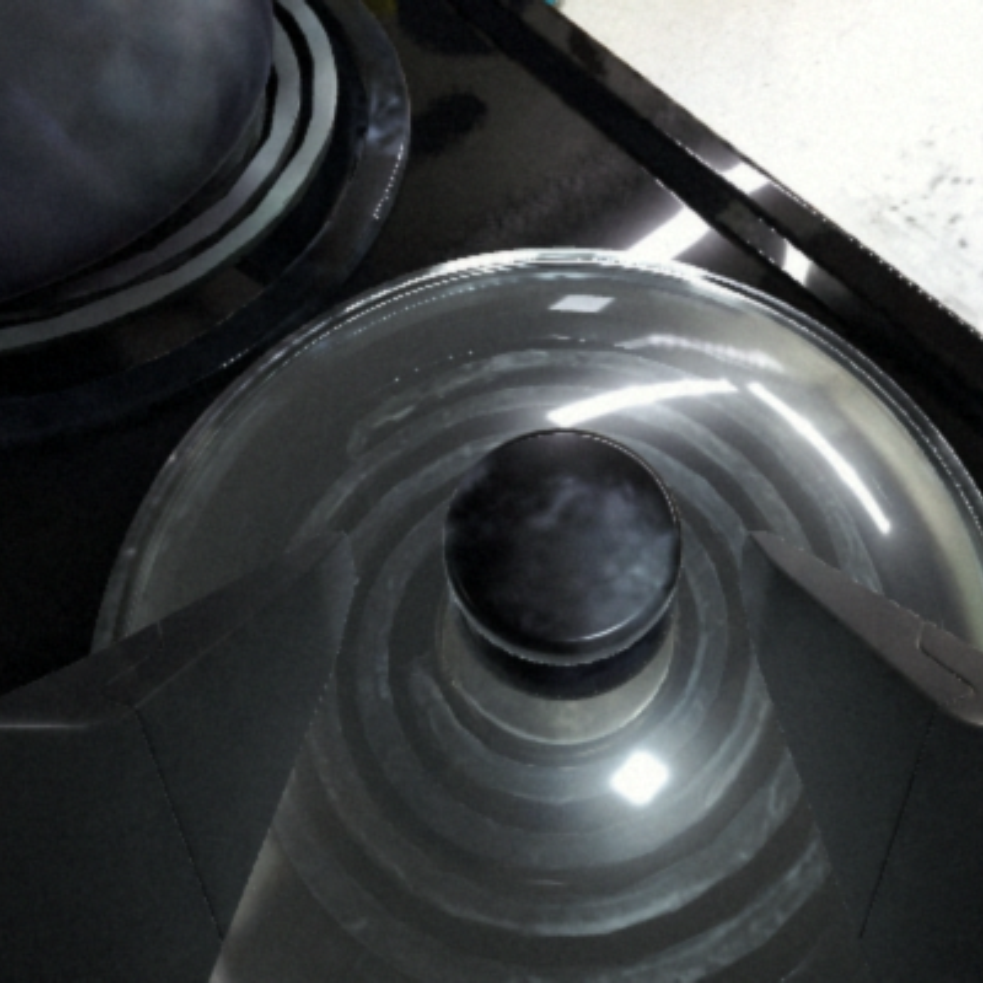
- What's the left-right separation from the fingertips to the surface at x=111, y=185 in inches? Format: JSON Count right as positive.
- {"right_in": -4.4}
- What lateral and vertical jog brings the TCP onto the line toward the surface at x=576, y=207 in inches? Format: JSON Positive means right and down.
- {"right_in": 0.3, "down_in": -1.8}
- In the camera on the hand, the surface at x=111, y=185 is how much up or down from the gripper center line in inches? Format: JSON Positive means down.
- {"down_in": -2.2}
